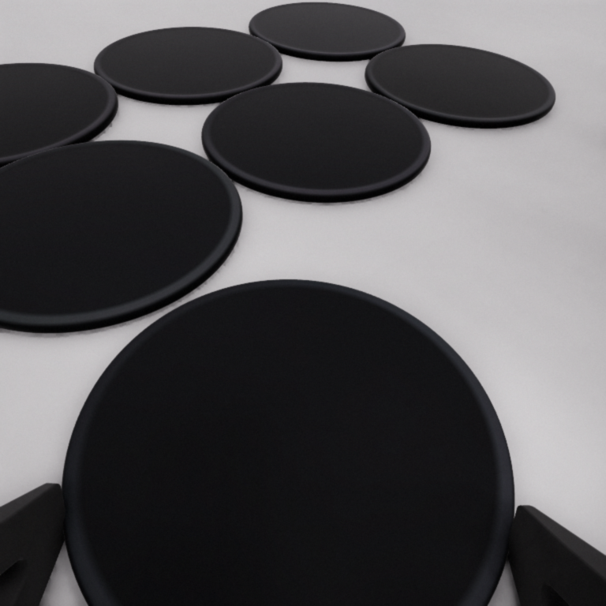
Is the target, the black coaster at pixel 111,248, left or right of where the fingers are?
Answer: Left.
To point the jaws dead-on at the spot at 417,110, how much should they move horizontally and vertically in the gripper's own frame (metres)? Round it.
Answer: Right by 0.06 metres / up by 0.09 metres.
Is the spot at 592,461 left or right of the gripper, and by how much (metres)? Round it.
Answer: Right by 0.08 metres.
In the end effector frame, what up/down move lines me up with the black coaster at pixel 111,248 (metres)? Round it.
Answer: Up by 0.04 metres.
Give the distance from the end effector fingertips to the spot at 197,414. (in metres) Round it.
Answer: 0.04 metres.
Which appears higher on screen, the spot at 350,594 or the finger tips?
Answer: The finger tips.
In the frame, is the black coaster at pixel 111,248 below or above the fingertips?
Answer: Above.
